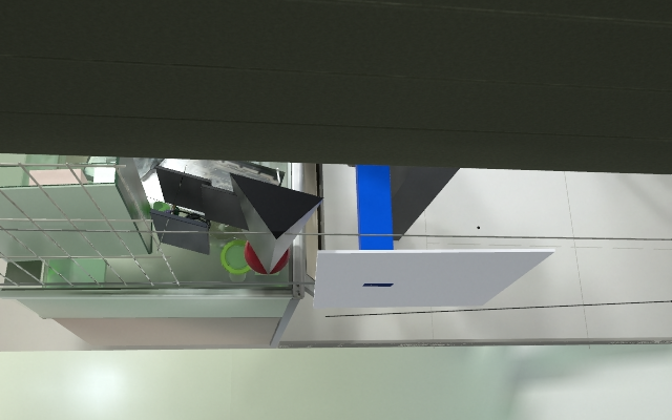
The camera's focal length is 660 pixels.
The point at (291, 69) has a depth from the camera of 22.2 inches.
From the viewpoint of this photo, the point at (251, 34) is 20.2 inches away.
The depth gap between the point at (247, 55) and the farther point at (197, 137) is 5.6 inches.
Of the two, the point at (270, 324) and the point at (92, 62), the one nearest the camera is the point at (92, 62).
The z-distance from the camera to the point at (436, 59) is 21.8 inches.
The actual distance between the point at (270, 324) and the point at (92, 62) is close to 54.6 inches.
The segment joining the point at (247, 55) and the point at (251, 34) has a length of 1.2 inches.
